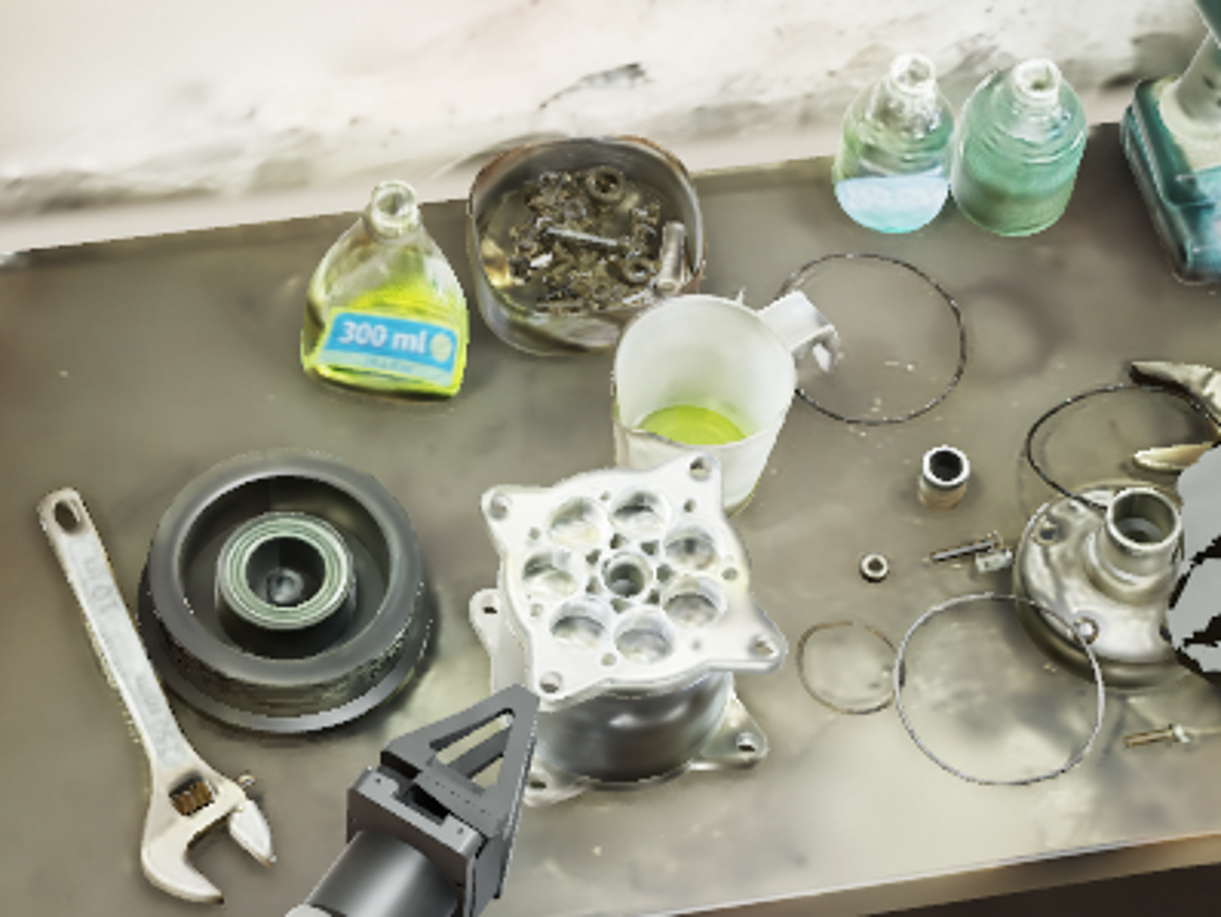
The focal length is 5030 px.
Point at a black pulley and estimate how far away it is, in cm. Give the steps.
Position in the image: (225, 605)
Endpoints: (283, 447), (283, 739)
Size in the image = 739 - 447 = 292 px
Physical size ≈ 14.6 cm
Distance from the camera = focal length * physical size / size in the image = 5030 * 14.6 / 292 = 251.5 cm
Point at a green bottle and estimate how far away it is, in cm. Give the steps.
Position in the image: (900, 170)
Endpoints: (840, 130), (953, 153)
Size in the image = sqrt((953 - 840)^2 + (153 - 130)^2) = 115 px
Physical size ≈ 5.9 cm
Distance from the camera = focal length * physical size / size in the image = 5030 * 5.9 / 115 = 258.1 cm
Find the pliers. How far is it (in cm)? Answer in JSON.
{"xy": [1210, 387], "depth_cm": 257.3}
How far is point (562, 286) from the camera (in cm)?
256.7
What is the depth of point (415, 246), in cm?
244.6
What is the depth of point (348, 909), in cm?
225.8
